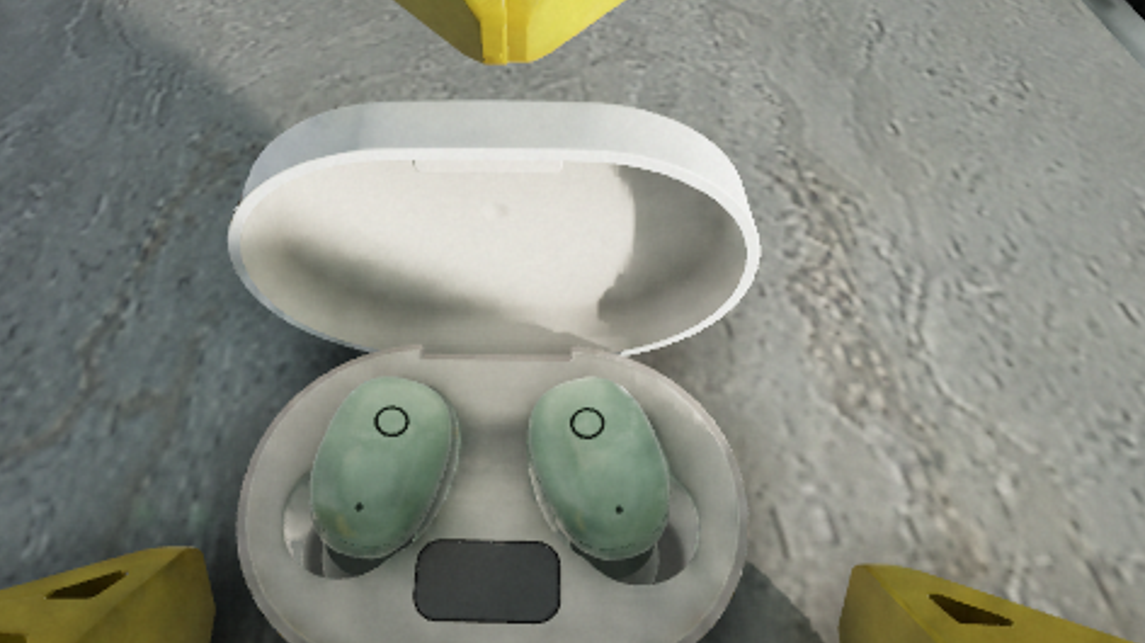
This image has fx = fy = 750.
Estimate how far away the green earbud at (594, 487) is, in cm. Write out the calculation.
Actual size ≈ 1.4 cm
Endpoints: (546, 503), (664, 464)
Size in the image = √((664 − 546)² + (503 − 464)²) = 124 px
Distance = focal length × actual size ÷ size in the image = 750 × 1.4 ÷ 124 = 8.5 cm
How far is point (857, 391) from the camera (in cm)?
11.5
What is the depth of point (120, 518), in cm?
10.5
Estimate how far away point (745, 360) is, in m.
0.118
